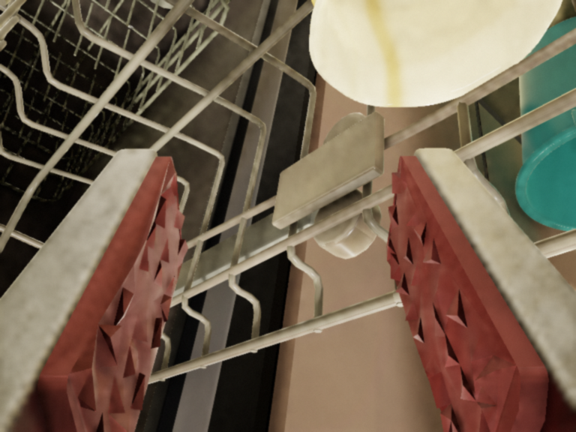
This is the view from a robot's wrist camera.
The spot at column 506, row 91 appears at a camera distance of 33in.
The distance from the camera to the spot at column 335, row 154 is 7in.
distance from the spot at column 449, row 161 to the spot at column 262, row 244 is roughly 7in
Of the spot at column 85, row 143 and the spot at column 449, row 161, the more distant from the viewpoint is the spot at column 85, row 143.
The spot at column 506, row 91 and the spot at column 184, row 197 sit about 28in from each other.
